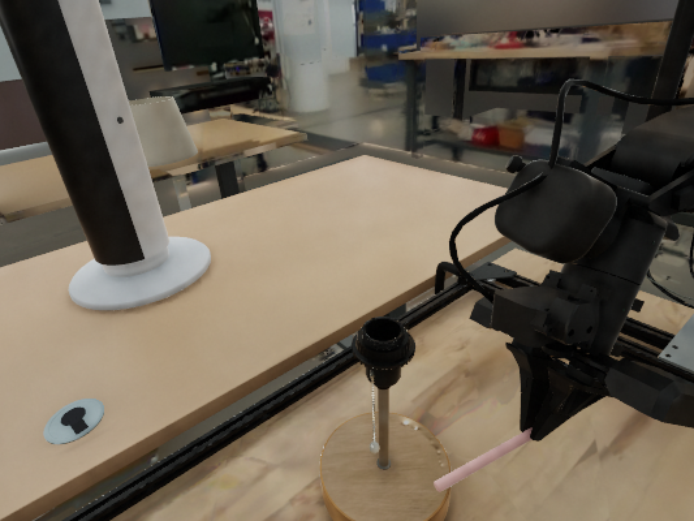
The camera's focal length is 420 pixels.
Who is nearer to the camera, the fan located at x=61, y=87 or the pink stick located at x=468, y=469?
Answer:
The pink stick.
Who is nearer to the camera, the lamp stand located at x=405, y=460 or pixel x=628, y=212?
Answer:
Pixel x=628, y=212.
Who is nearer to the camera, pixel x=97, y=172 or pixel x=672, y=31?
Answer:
Pixel x=97, y=172.
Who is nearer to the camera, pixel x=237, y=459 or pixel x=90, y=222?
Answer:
Pixel x=237, y=459.
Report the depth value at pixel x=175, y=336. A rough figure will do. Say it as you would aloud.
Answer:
Seventy centimetres.
